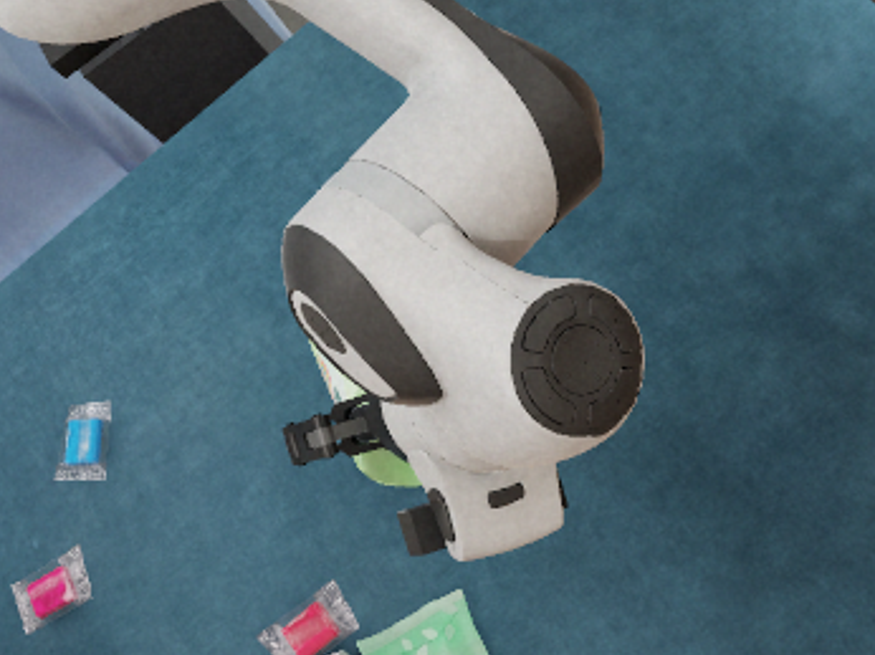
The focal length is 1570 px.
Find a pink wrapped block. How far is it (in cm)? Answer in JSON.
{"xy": [69, 590], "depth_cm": 126.3}
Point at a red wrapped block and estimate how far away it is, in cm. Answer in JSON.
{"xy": [294, 641], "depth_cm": 117.4}
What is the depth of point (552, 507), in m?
0.849
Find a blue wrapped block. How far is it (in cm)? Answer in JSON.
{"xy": [89, 453], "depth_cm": 129.4}
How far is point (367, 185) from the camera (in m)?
0.738
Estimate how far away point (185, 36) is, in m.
1.456
